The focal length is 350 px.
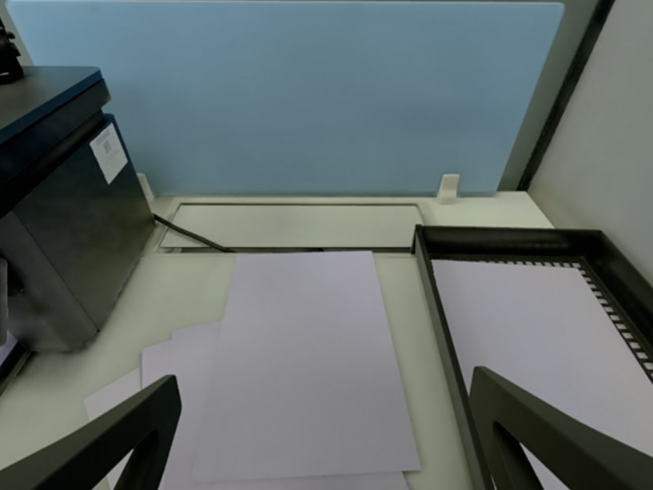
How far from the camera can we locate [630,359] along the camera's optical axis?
416 mm

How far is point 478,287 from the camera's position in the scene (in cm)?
49.4

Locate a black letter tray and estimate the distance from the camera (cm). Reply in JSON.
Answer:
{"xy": [586, 248], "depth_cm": 53.2}

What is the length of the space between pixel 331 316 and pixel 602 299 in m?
0.38

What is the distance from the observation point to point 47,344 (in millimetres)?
401

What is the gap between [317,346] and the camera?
1.380 ft

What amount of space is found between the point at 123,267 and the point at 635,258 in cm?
69.9

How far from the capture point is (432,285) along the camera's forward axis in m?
0.43

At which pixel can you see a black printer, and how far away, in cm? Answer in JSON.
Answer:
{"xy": [21, 223], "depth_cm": 31.7}

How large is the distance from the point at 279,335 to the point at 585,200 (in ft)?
1.71

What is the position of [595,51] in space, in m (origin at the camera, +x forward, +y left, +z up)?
(0.531, -0.414, 0.299)

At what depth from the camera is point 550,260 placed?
0.54m

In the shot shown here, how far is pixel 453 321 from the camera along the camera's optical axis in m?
0.45

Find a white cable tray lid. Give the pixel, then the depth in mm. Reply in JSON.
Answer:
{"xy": [258, 224], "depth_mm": 598}

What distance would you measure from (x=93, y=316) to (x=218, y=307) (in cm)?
14.5

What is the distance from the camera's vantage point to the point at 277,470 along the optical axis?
326mm

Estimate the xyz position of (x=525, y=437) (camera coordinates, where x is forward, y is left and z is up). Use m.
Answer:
(0.079, -0.044, -0.043)

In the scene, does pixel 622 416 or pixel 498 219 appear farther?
pixel 498 219

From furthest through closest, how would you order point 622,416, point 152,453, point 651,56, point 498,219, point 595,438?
1. point 498,219
2. point 651,56
3. point 622,416
4. point 152,453
5. point 595,438

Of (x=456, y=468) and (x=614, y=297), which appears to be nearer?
(x=456, y=468)
